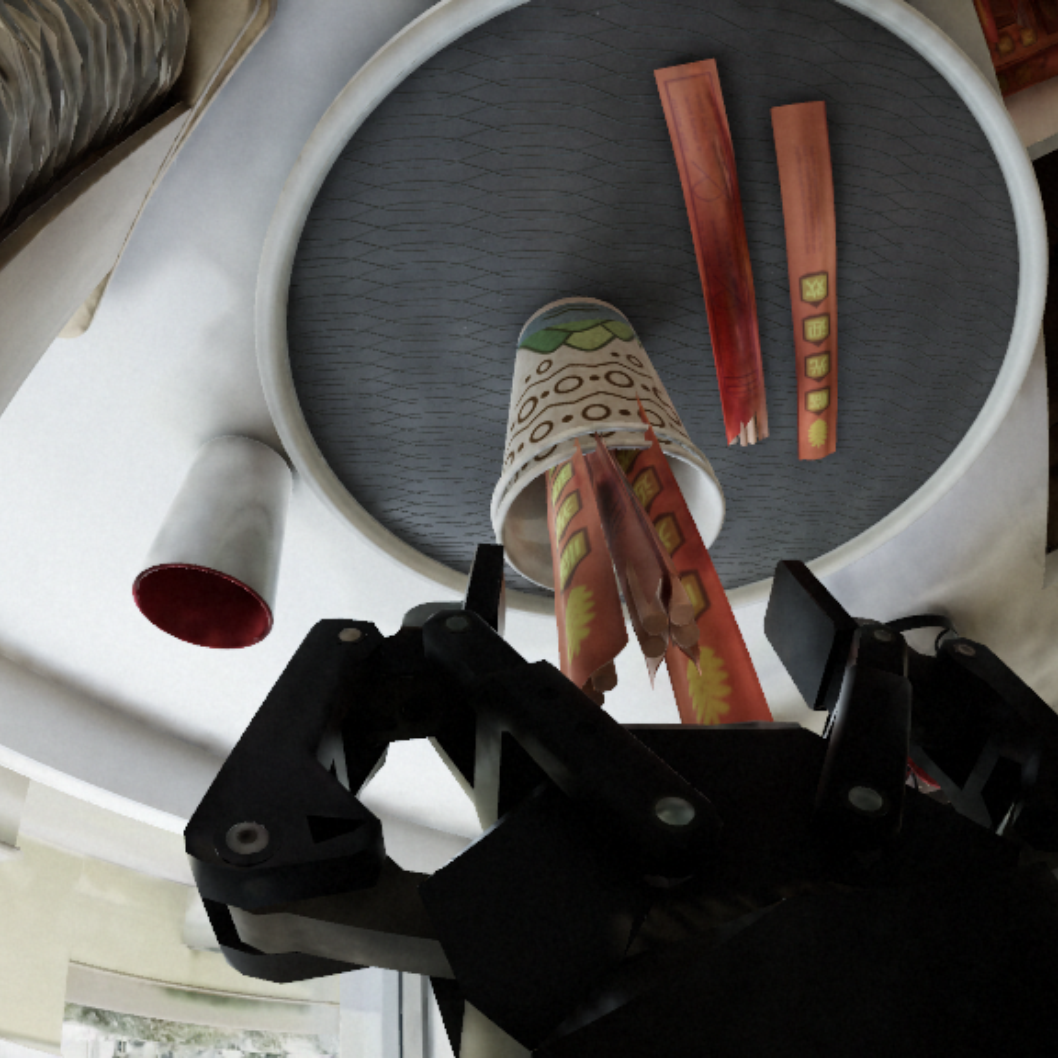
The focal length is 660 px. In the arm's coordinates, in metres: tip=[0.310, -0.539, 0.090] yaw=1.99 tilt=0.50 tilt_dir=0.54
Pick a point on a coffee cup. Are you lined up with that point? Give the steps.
Coffee cup: pixel (557, 403)
Spot straight below the gripper: (628, 528)
Gap right in the image ~ -0.013 m
Gap up in the image ~ -0.017 m (as if seen from straight overhead; perspective puts the point's pixel above the landing spot)
Image right, in the arm's axes = (cos(yaw), sin(yaw)) = (cos(1.99), sin(1.99)) = (-0.407, 0.913)
Image up, in the arm's axes = (-sin(yaw), cos(yaw)) = (-0.913, -0.407)
Move = gap right * image right + gap up * image up = -0.013 * (-0.407, 0.913) + (-0.017) * (-0.913, -0.407) = (0.021, -0.005) m
Goal = tip + move = (0.310, -0.539) + (0.021, -0.005) = (0.331, -0.544) m
Length of the move = sqrt(0.021**2 + (-0.005)**2) = 0.022 m
Lined up (within 0.02 m)? 0.022 >= 0.02, so no
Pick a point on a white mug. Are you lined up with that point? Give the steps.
White mug: pixel (234, 537)
Spot straight below the gripper: (628, 528)
Gap right in the image ~ -0.176 m
Gap up in the image ~ -0.133 m
Image right, in the arm's axes = (cos(yaw), sin(yaw)) = (cos(1.99), sin(1.99)) = (-0.407, 0.913)
Image up, in the arm's axes = (-sin(yaw), cos(yaw)) = (-0.913, -0.407)
Move = gap right * image right + gap up * image up = -0.176 * (-0.407, 0.913) + (-0.133) * (-0.913, -0.407) = (0.193, -0.107) m
Goal = tip + move = (0.310, -0.539) + (0.193, -0.107) = (0.503, -0.646) m
Length of the move = sqrt(0.193**2 + (-0.107)**2) = 0.221 m
Lined up (within 0.02 m)? 0.221 >= 0.02, so no
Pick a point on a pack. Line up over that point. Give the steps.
Pack: pixel (697, 142)
Spot straight below the gripper: (628, 528)
Gap right in the image ~ 0.045 m
Gap up in the image ~ 0.064 m
Image right, in the arm's axes = (cos(yaw), sin(yaw)) = (cos(1.99), sin(1.99)) = (-0.407, 0.913)
Image up, in the arm's axes = (-sin(yaw), cos(yaw)) = (-0.913, -0.407)
Move = gap right * image right + gap up * image up = 0.045 * (-0.407, 0.913) + 0.064 * (-0.913, -0.407) = (-0.077, 0.015) m
Goal = tip + move = (0.310, -0.539) + (-0.077, 0.015) = (0.233, -0.524) m
Length of the move = sqrt((-0.077)**2 + 0.015**2) = 0.078 m
Already lined up (within 0.02 m)? 0.078 >= 0.02, so no
